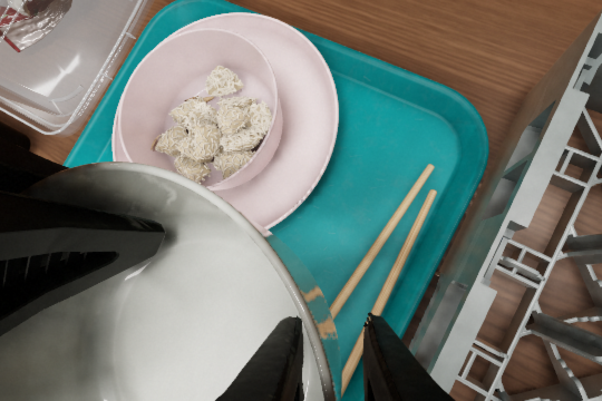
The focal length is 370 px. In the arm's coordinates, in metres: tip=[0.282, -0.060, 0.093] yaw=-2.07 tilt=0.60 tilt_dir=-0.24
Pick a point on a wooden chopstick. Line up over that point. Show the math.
Wooden chopstick: pixel (414, 234)
Where the gripper would land: (378, 296)
Error right in the picture ≈ 0.025 m
Error up in the picture ≈ 0.043 m
Picture right, in the arm's axes = (cos(yaw), sin(yaw)) = (cos(-2.07), sin(-2.07)) = (-0.479, -0.878)
Picture up, in the arm's axes = (-sin(yaw), cos(yaw)) = (0.878, -0.479)
Move = error right × picture right + error up × picture up = 0.025 × (-0.479, -0.878) + 0.043 × (0.878, -0.479) = (0.026, -0.043) m
New position = tip + move = (0.282, -0.060) + (0.026, -0.043) = (0.308, -0.103) m
Length of the move = √(0.026² + (-0.043)²) = 0.050 m
Lined up before moving (within 0.02 m)? 0.050 ≥ 0.02, so no
